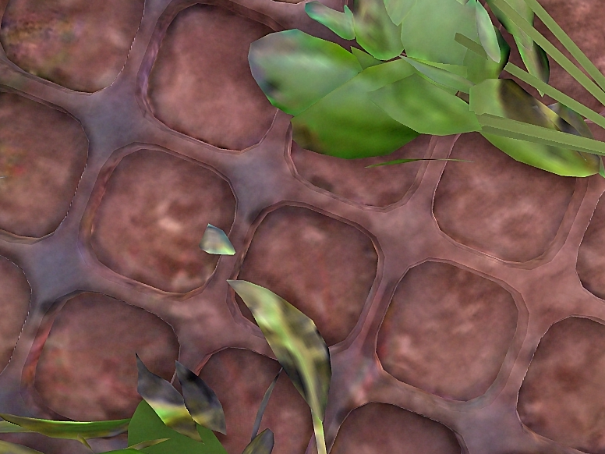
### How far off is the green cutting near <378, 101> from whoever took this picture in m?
0.13 m

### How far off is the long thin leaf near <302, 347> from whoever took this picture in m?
0.14 m

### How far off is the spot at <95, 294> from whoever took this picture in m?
0.15 m

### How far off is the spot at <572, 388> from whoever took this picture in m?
0.15 m

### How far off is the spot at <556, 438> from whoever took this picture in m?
0.15 m

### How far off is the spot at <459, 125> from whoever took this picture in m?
0.13 m

